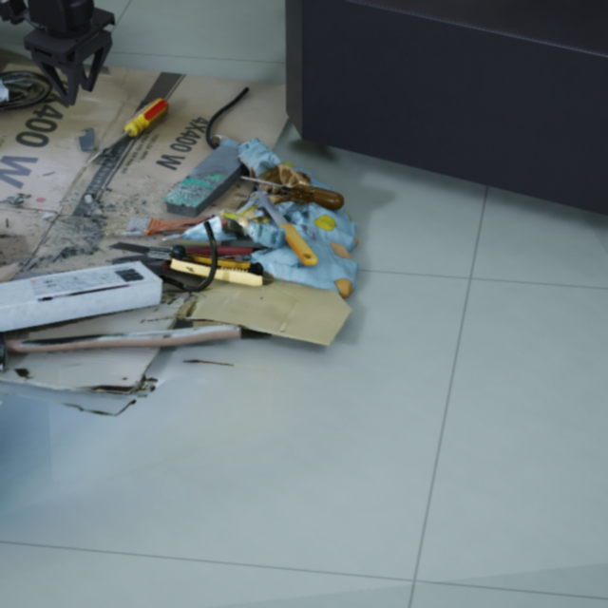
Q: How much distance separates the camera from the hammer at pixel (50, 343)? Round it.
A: Approx. 2.4 meters
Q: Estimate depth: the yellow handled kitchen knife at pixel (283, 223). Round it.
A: Approx. 2.6 meters
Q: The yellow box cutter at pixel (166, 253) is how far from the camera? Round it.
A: Approx. 2.5 meters
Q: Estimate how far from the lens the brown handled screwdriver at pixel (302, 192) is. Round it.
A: Approx. 2.7 meters
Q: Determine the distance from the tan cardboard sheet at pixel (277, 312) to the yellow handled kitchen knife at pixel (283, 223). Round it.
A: Approx. 0.2 meters
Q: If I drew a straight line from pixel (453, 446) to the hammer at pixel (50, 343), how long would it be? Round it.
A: Approx. 0.5 meters
